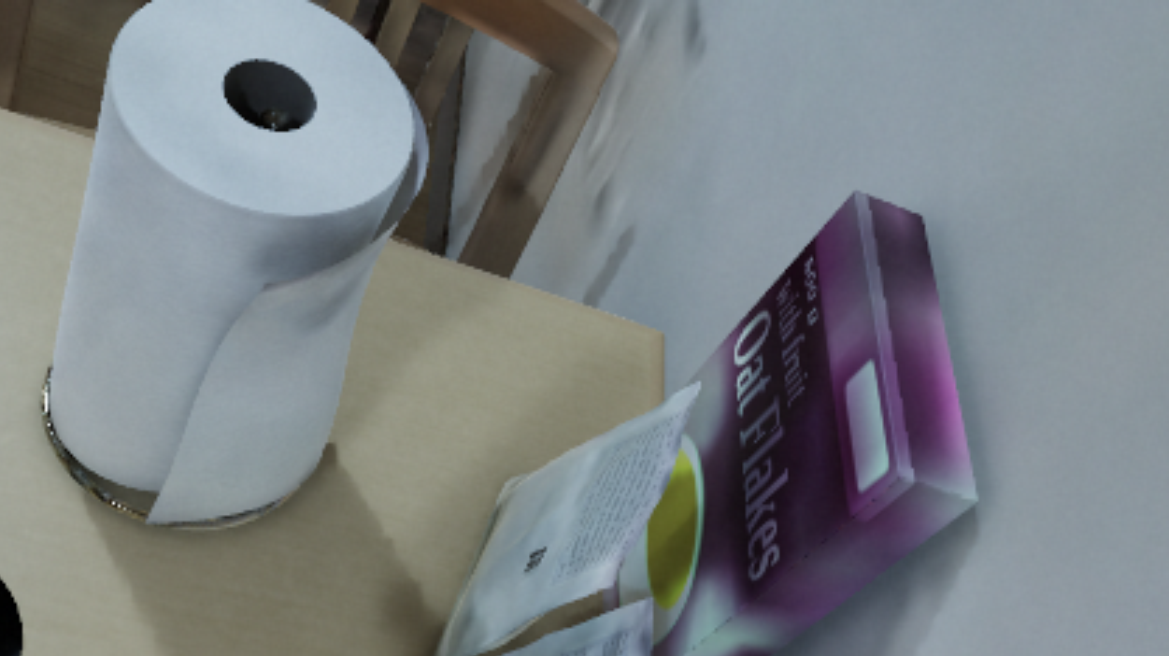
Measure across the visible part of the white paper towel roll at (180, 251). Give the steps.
Physical size ≈ 13.7 cm
Edge pixels: (78, 231), (363, 289)
Apparent size = √((363 - 78)² + (289 - 231)²) = 291 px
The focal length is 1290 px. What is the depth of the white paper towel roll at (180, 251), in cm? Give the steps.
Depth = focal length · physical size / apparent size = 1290 · 13.7 / 291 = 60.7 cm
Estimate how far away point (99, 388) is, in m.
0.691
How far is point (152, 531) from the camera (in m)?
0.766
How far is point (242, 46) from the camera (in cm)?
59.5
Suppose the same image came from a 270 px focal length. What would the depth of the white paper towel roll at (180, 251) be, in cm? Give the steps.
Depth = focal length · physical size / apparent size = 270 · 13.7 / 291 = 12.7 cm
